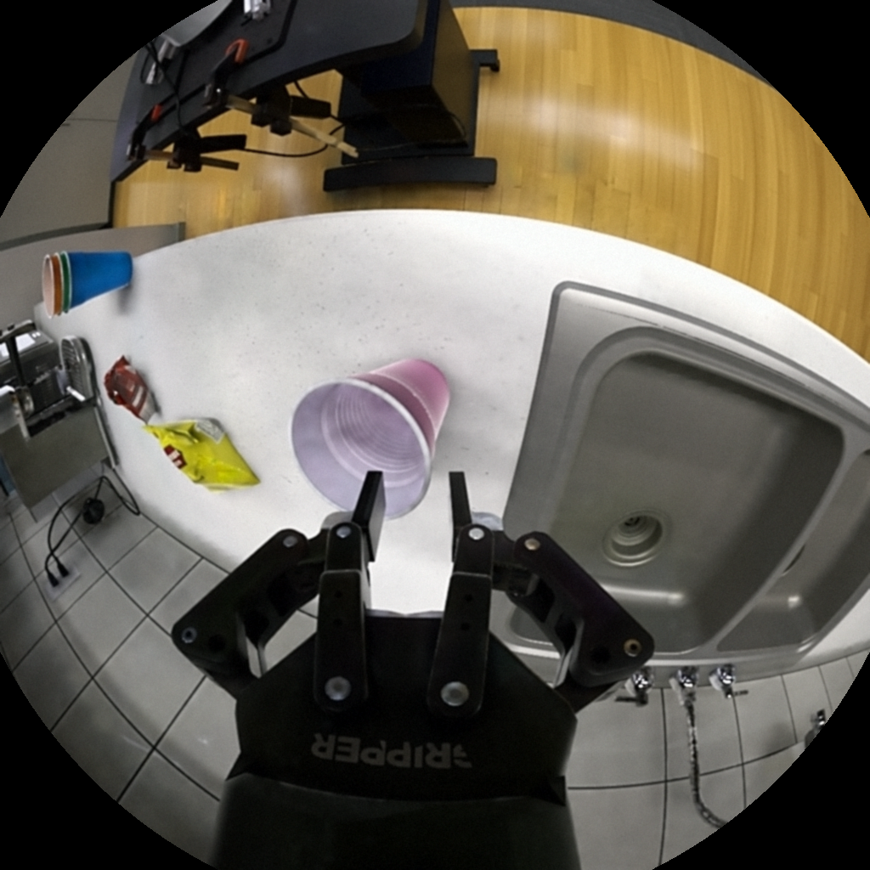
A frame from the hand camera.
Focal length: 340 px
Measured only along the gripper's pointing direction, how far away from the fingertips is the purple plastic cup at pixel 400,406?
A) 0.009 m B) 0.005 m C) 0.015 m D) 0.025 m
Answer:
D)
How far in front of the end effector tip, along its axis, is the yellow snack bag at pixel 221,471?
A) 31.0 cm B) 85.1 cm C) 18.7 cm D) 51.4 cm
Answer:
C)
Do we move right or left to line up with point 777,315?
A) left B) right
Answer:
B)
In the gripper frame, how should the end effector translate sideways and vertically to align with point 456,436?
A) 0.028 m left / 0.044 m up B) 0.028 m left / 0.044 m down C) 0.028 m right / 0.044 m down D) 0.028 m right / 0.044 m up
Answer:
C)
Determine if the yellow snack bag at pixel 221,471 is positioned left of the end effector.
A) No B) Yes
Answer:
B)
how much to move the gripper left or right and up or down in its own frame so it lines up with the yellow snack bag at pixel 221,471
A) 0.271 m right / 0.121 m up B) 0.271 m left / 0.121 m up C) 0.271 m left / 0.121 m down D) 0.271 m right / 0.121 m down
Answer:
C)
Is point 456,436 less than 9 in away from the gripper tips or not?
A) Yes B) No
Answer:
A)
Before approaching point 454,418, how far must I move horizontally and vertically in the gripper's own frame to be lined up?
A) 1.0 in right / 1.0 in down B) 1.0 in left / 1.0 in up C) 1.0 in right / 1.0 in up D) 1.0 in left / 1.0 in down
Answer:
A)
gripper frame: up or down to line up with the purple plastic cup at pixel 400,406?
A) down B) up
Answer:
B)
